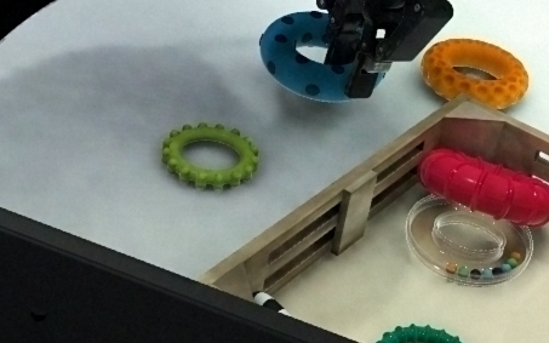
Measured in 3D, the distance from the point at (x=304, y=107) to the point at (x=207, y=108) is 7.5cm.
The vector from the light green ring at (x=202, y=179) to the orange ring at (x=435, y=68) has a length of 24.4cm.
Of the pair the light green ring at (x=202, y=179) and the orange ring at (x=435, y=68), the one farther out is the orange ring.
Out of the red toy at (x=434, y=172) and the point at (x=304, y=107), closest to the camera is the red toy at (x=434, y=172).
